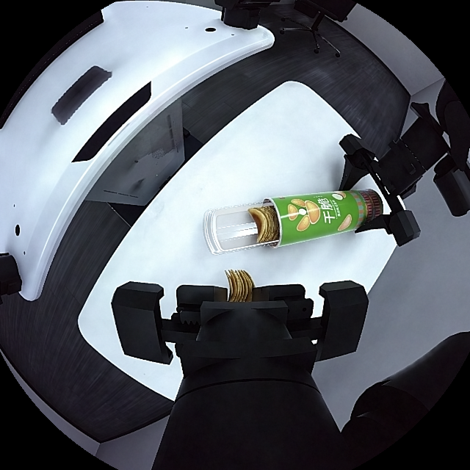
wrist-cam fingertip alignment to the transparent container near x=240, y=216 (centimeters) = right: 0.3, up: 8.9
tool tip to the transparent container along axis (centimeters) = 6.5
